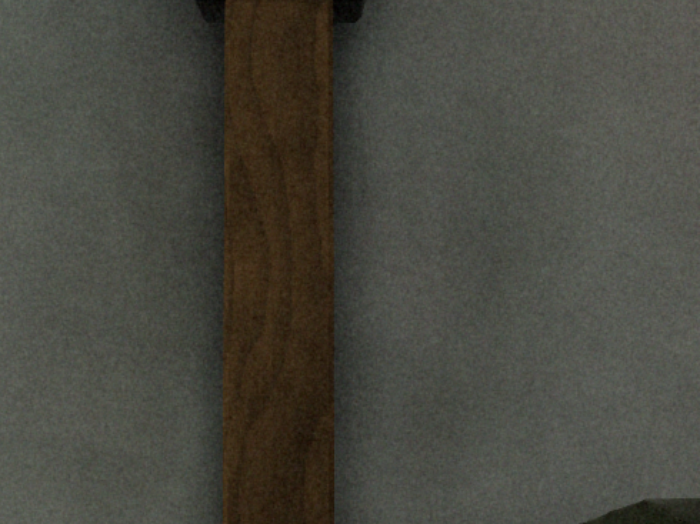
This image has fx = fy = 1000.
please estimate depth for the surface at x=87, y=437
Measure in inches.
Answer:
Depth: 6.6 inches.
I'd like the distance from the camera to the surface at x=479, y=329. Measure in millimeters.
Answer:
Close to 171 millimeters.
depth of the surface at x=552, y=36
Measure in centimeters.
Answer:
I'd estimate 17.0 centimeters.
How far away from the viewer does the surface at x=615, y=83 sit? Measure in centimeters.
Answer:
Its depth is about 17.1 centimeters.
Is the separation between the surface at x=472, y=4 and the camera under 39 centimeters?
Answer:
yes
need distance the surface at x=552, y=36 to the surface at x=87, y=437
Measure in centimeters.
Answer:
My estimate is 10.4 centimeters.
